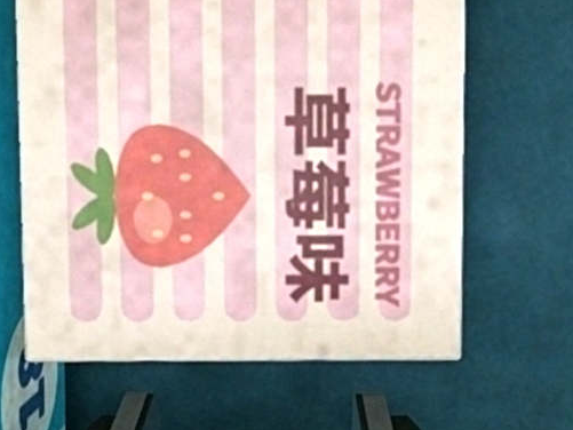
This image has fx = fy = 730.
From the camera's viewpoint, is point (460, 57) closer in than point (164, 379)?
yes
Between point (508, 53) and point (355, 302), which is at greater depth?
point (508, 53)
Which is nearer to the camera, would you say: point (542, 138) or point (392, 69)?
point (392, 69)
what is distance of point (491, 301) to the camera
207 mm
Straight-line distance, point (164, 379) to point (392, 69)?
111 mm
